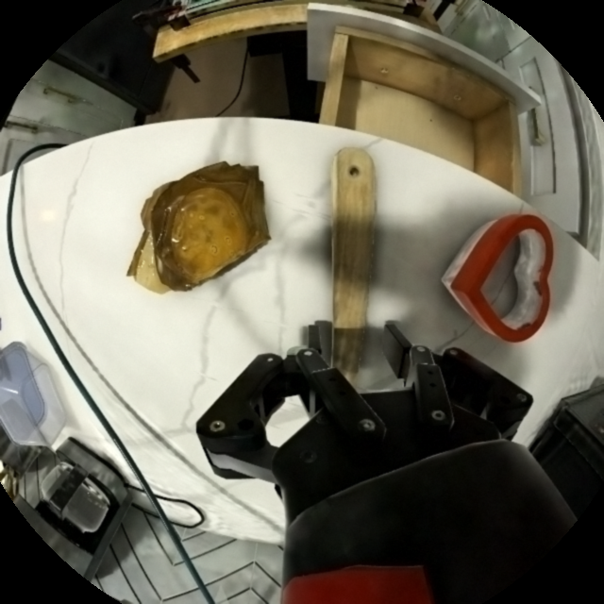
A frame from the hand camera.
what is distance of the wooden spoon at (345,345) to the camera
Use millimetres. Return JSON.
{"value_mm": 170}

Give me the range from the camera to the spot at pixel (74,322). Use millimetres. Return JSON.
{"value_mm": 182}

Has the heart shaped container at (538,234) got more than 70 mm of space between it and the camera? Return JSON.
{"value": true}

Say whether the spot at pixel (409,178) sits closer to the lens than the spot at pixel (312,116) does. Return JSON.
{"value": true}

